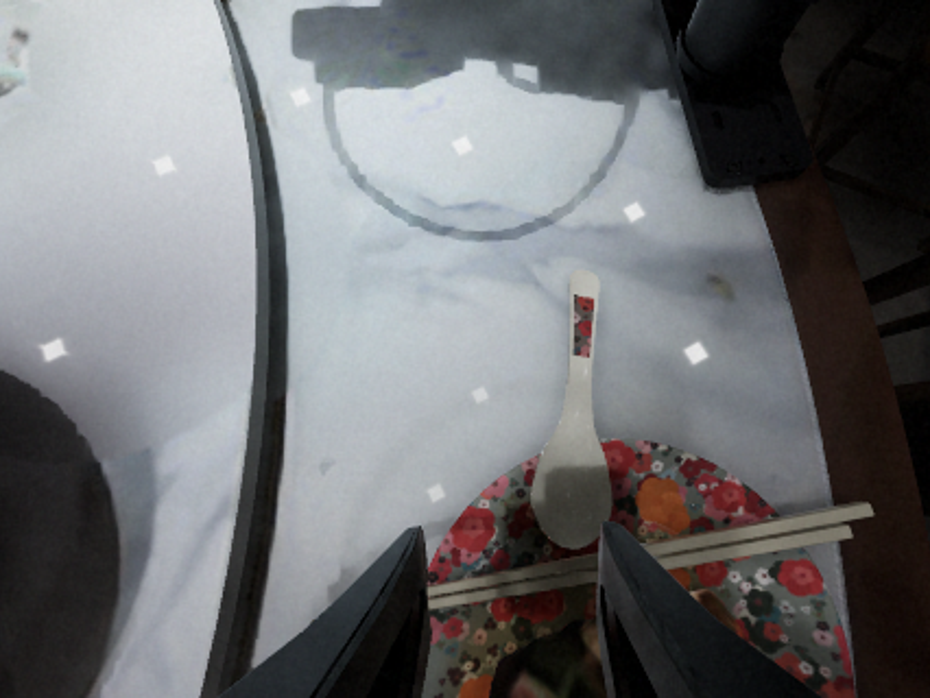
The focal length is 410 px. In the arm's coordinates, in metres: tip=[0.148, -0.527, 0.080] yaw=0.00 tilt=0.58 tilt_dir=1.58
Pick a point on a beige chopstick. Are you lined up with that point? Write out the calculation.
Beige chopstick: at (784, 524)
Spot straight below the gripper: (514, 488)
Error right in the picture ≈ 0.134 m
Error up in the picture ≈ -0.020 m
Picture right, in the arm's axes = (cos(yaw), sin(yaw)) = (cos(0.00), sin(0.00)) = (1.000, 0.000)
Picture up, in the arm's axes = (-sin(yaw), cos(yaw)) = (0.000, 1.000)
Move = error right × picture right + error up × picture up = 0.134 × (1.000, 0.000) + (-0.020) × (0.000, 1.000) = (0.134, -0.020) m
Target = tip + move = (0.148, -0.527) + (0.134, -0.020) = (0.282, -0.547) m
Distance to move = √(0.134² + (-0.020)²) = 0.135 m
Lined up (within 0.02 m)? 0.135 ≥ 0.02, so no
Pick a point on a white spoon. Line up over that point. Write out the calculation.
White spoon: at (581, 472)
Spot straight below the gripper: (514, 488)
Error right in the picture ≈ 0.035 m
Error up in the picture ≈ 0.008 m
Picture right, in the arm's axes = (cos(yaw), sin(yaw)) = (cos(0.00), sin(0.00)) = (1.000, 0.000)
Picture up, in the arm's axes = (-sin(yaw), cos(yaw)) = (0.000, 1.000)
Move = error right × picture right + error up × picture up = 0.035 × (1.000, 0.000) + 0.008 × (0.000, 1.000) = (0.035, 0.008) m
Target = tip + move = (0.148, -0.527) + (0.035, 0.008) = (0.183, -0.519) m
Distance to move = √(0.035² + 0.008²) = 0.036 m
Lined up before the move (within 0.02 m)? 0.036 ≥ 0.02, so no
